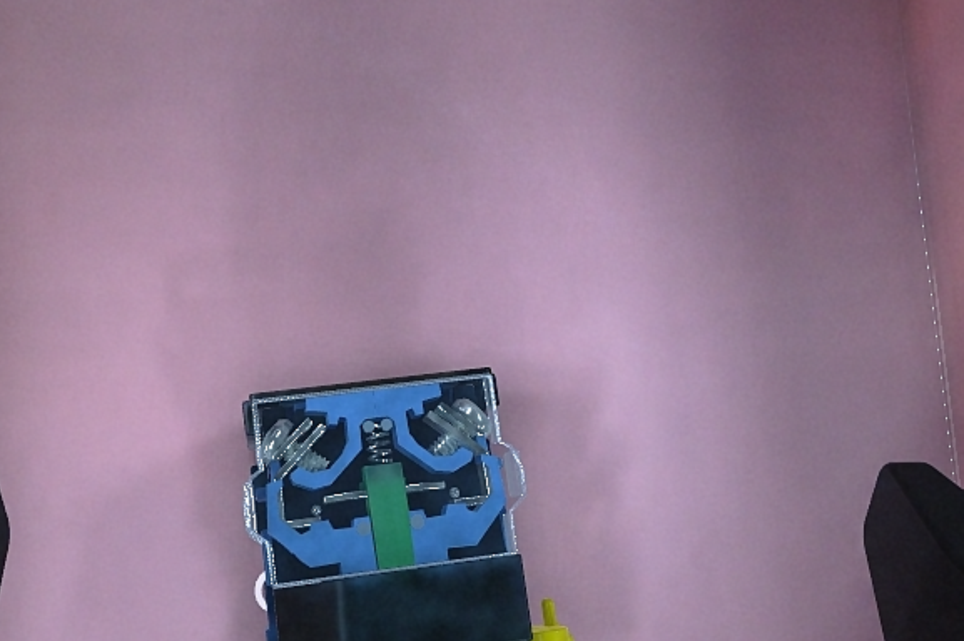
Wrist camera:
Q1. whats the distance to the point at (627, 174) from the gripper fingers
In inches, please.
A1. Around 3.4 in

